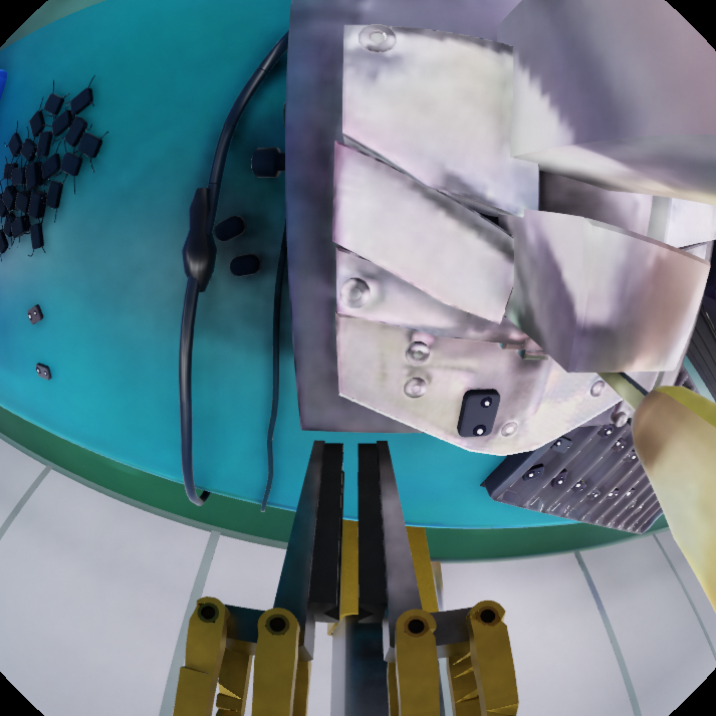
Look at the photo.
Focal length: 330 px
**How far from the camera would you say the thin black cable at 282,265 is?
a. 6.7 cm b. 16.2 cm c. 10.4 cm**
b

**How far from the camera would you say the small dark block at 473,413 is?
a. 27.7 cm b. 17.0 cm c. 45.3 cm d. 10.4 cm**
d

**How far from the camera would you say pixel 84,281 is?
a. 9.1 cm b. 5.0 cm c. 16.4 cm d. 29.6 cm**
c

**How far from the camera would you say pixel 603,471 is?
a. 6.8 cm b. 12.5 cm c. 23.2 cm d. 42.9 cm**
c

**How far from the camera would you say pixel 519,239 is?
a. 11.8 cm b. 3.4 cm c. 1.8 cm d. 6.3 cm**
d

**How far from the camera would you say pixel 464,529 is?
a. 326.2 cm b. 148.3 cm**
b

